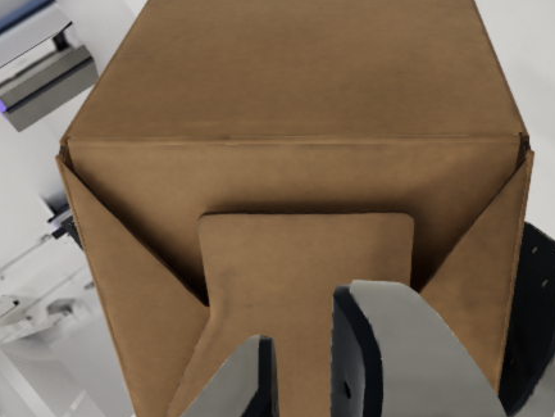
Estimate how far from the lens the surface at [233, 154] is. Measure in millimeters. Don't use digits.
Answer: one hundred twenty-five millimetres
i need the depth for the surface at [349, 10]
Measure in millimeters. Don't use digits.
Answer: one hundred seventy millimetres
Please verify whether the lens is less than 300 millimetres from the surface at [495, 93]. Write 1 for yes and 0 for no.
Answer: 1
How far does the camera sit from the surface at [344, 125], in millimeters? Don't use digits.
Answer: one hundred twenty-five millimetres
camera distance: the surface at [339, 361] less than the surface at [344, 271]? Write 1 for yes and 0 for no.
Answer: 1
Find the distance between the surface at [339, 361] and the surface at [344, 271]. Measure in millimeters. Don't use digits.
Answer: forty-one millimetres
